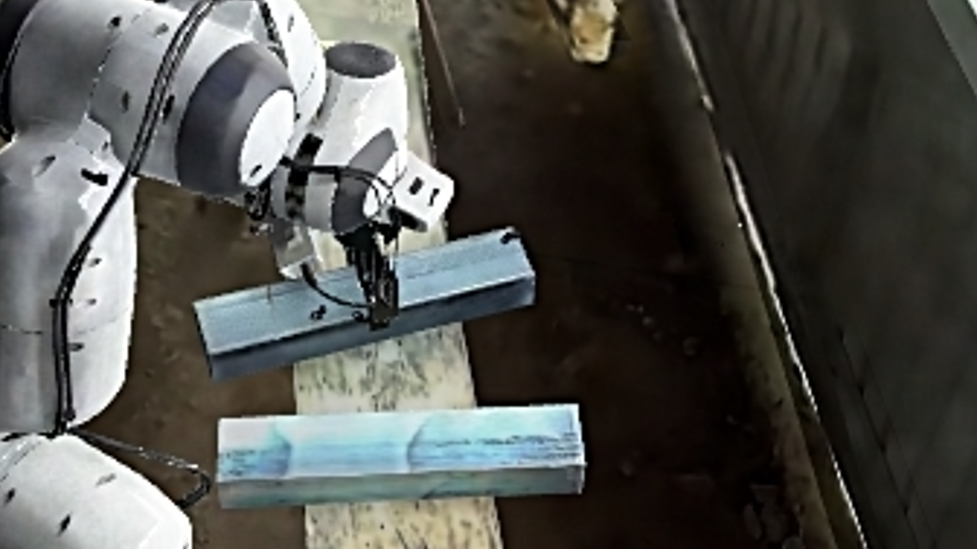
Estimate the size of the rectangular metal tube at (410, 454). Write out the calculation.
True size ≈ 35.6 cm
Edges: (218, 463), (581, 447)
Apparent size = √((581 - 218)² + (463 - 447)²) = 363 px
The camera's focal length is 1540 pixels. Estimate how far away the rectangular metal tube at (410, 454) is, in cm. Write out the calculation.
Depth = focal length · true size / apparent size = 1540 · 35.6 / 363 = 151.0 cm
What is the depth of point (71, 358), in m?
1.002
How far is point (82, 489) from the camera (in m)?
1.075
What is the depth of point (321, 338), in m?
1.632
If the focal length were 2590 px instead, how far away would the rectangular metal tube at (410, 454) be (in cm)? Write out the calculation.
Depth = focal length · true size / apparent size = 2590 · 35.6 / 363 = 254.0 cm
